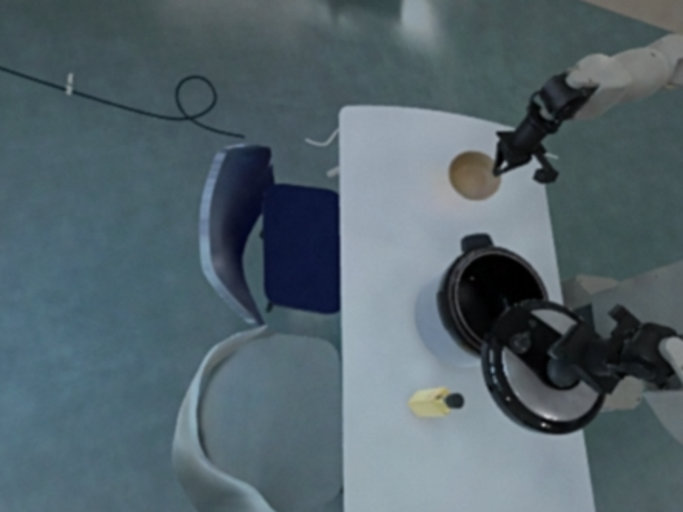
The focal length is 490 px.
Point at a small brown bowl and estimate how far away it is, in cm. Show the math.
Position in the image: (469, 173)
Endpoints: (474, 151), (474, 200)
Span in the image = 200 - 151 = 49 px
Real span ≈ 10.8 cm
Depth = focal length · real span / span in the image = 490 · 10.8 / 49 = 108.0 cm
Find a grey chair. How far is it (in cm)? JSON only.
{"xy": [289, 446], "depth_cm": 132.8}
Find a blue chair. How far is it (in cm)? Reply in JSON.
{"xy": [225, 230], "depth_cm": 154.1}
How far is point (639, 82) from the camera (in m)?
0.982
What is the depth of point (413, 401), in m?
1.102
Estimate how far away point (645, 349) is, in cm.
65.9
